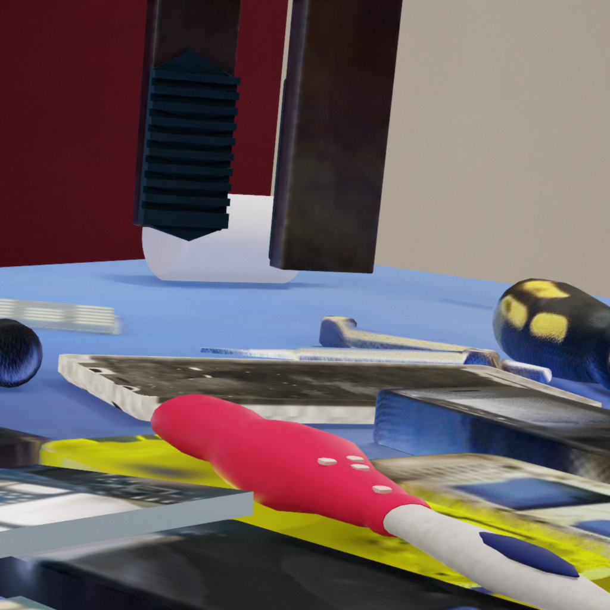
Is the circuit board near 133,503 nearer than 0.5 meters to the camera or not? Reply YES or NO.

YES

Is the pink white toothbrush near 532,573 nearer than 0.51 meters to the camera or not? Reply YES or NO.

YES

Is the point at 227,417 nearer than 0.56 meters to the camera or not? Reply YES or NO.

YES

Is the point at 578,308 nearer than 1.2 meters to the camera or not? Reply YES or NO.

YES

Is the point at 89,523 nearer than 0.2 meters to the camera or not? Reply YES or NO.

NO

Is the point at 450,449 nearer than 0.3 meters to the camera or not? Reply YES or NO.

NO

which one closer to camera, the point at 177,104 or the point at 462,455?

The point at 462,455

